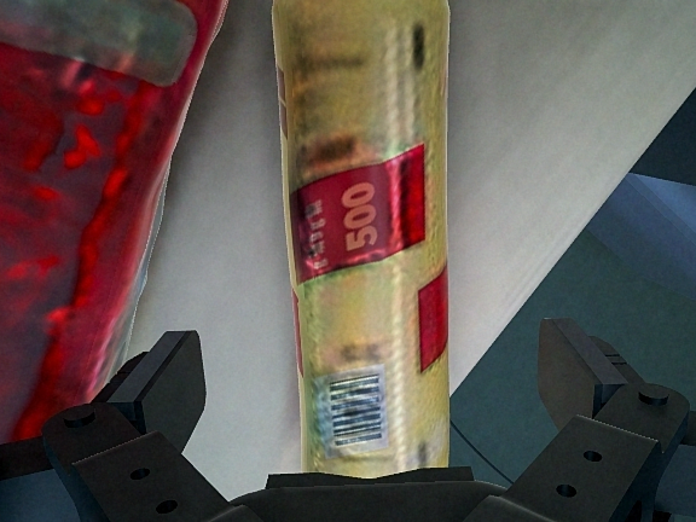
Prompt: Calculate the distance from the spot at x=322, y=47 to the spot at x=18, y=508. (in inches) Leave out the unit.
Response: 5.3

Prompt: what depth is the spot at x=18, y=508 at
(in inches) Leave out the unit.
Response: 4.0

Prompt: How much greater is the camera distance to the spot at x=585, y=164 than to the spot at x=22, y=22, in inches? Leave out the unit.
Response: 4.4

Prompt: Between the spot at x=70, y=163 and the spot at x=71, y=201, what's the distance, in inches? Leave out the unit.
Response: 0.4

Prompt: In this picture, how far from the camera is the spot at x=322, y=47, in inches? Leave out the unit.
Response: 6.9

Prompt: For the log: distance between the spot at x=69, y=363 and the spot at x=22, y=22, in inches? Leave out the unit.
Response: 3.6

Prompt: How far does the spot at x=70, y=163 lie from the point of view of this shot, in inches? Leave out the unit.
Response: 6.2

